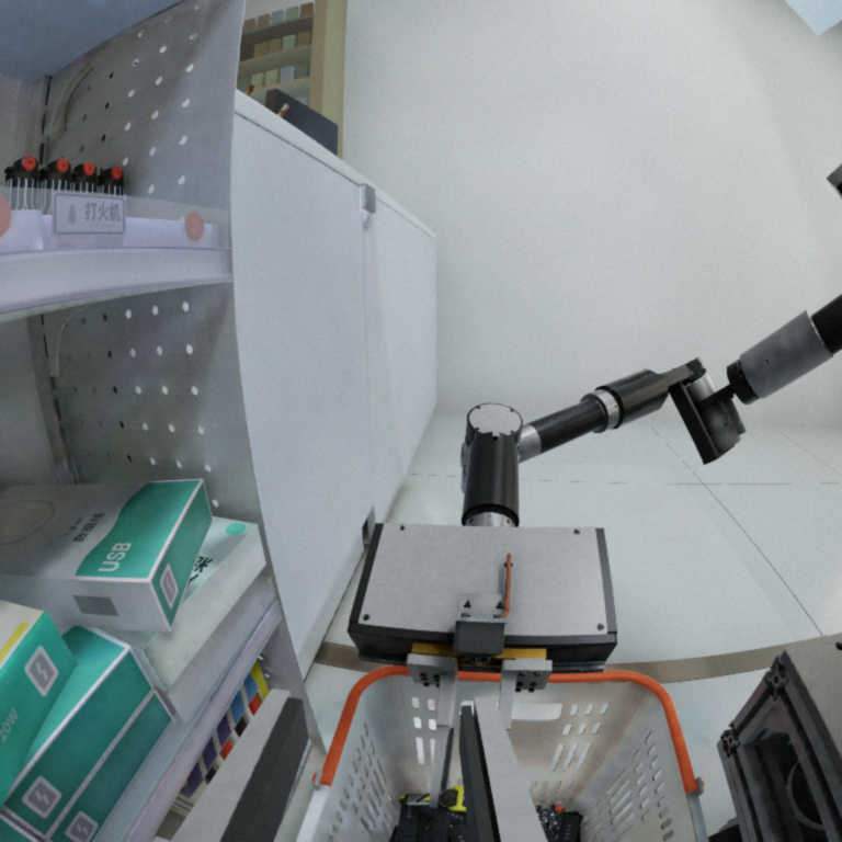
end effector line-up move for the spot at pixel (88,499) - 19.0 cm left, 1.4 cm up
Image up/down needed from the gripper's centerline for the spot at pixel (65,686) - down
TCP correction for the spot at pixel (56,495) - 22.2 cm left, 1.4 cm up
fingertip-to-white basket at (636,693) lateral offset - 24.2 cm right
